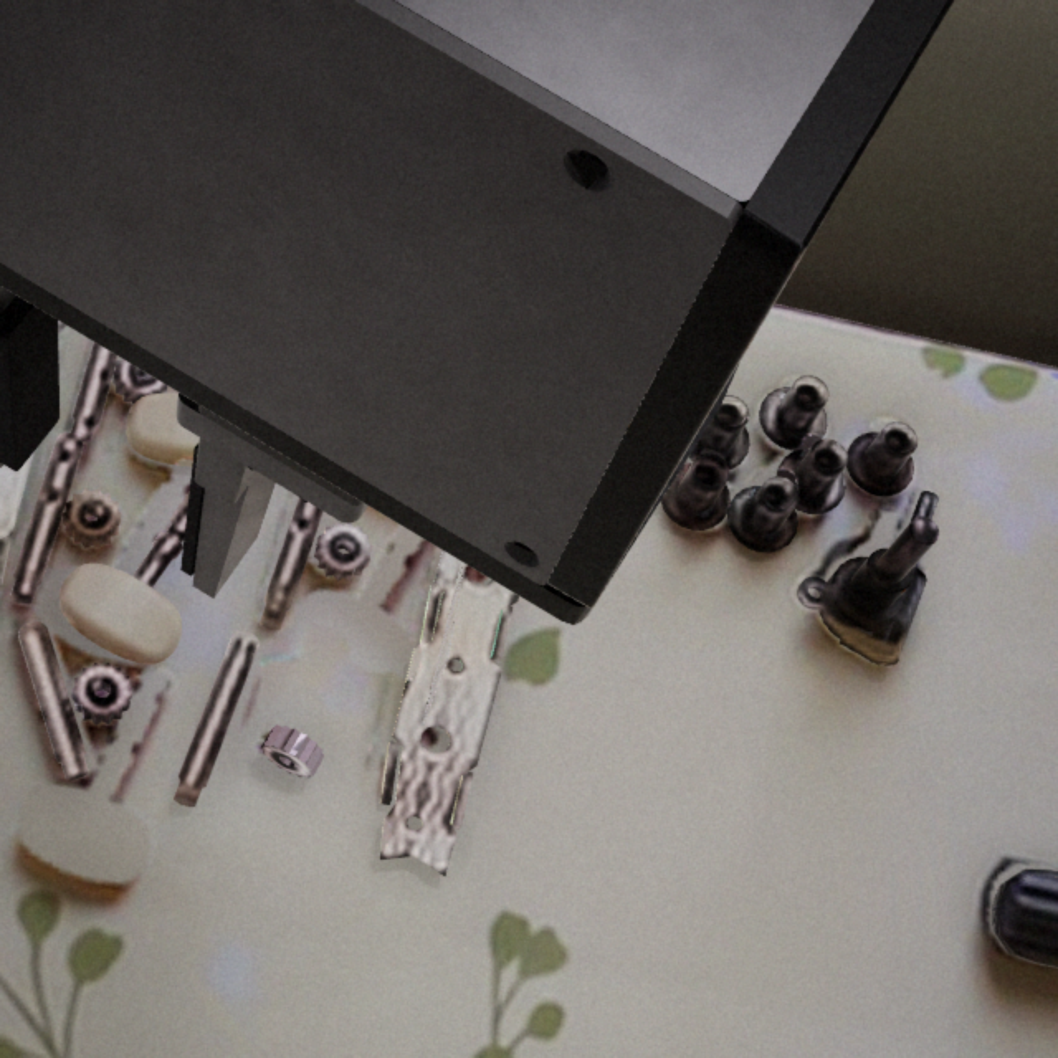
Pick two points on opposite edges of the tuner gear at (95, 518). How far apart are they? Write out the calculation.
True size ≈ 1.1 cm
Endpoints: (62, 518), (120, 518)
Size in the image = 120 - 62 = 58 px
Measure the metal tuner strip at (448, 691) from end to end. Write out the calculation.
True size ≈ 5.5 cm
Endpoints: (405, 857), (477, 585)
Size in the image = √((477 - 405)² + (857 - 585)²) = 281 px
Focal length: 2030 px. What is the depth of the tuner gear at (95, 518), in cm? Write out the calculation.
Depth = focal length × true size / size in the image = 2030 × 1.1 / 58 = 38.5 cm
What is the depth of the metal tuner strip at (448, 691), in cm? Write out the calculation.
Depth = focal length × true size / size in the image = 2030 × 5.5 / 281 = 39.7 cm
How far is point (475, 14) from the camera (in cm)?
16.9
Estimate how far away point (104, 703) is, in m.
0.363
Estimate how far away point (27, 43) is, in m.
0.197
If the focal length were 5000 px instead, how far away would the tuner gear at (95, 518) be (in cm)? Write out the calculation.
Depth = focal length × true size / size in the image = 5000 × 1.1 / 58 = 94.8 cm
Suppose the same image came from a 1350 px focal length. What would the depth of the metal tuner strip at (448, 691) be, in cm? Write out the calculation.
Depth = focal length × true size / size in the image = 1350 × 5.5 / 281 = 26.4 cm
